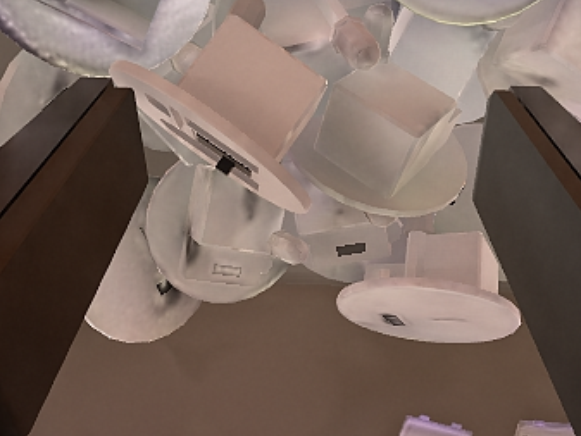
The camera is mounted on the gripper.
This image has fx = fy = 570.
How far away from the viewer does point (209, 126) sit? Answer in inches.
2.7 inches.

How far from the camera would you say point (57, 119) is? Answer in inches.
2.5 inches.

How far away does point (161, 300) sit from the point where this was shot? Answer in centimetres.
11.7 centimetres.

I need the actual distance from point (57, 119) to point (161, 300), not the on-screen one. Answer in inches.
2.4 inches.

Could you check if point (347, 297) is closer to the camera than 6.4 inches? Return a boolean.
True

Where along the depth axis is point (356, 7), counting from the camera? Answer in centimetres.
8.8 centimetres.

